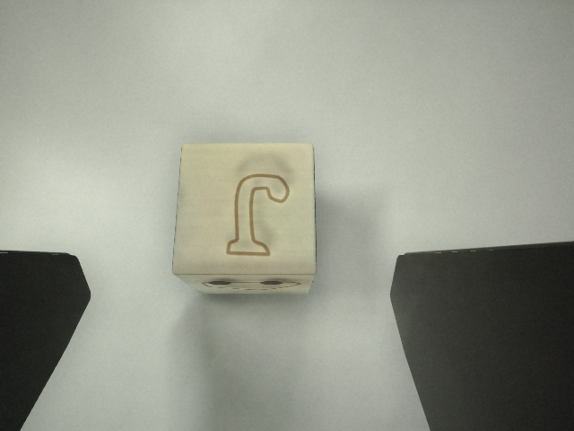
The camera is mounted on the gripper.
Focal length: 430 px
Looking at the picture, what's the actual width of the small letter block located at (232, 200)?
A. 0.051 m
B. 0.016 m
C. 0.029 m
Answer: C
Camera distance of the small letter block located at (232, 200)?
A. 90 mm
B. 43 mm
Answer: A
